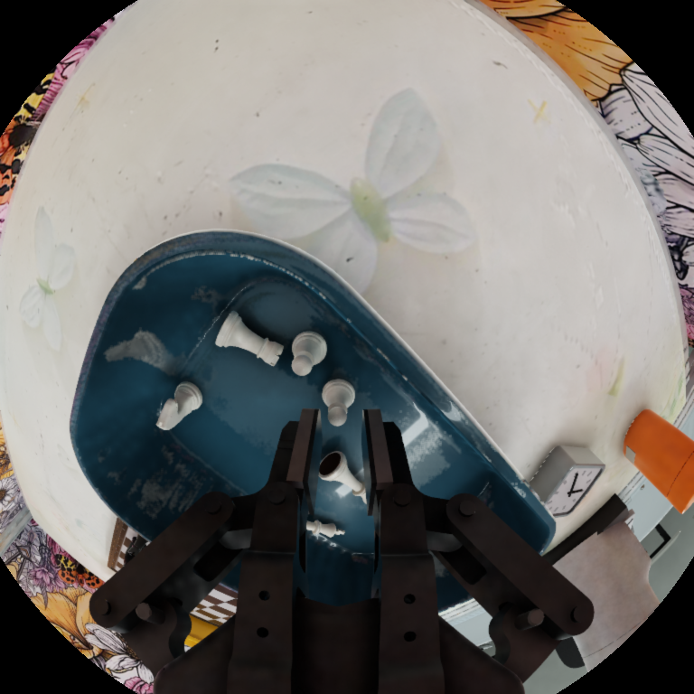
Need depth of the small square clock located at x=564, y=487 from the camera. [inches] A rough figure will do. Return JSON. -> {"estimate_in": 6}
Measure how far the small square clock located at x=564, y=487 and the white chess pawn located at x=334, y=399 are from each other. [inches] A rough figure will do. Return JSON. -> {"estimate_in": 7}
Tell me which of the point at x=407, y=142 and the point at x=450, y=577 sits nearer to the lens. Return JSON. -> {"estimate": "point at x=407, y=142"}
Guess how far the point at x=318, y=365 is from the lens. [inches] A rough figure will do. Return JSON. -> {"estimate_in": 5}
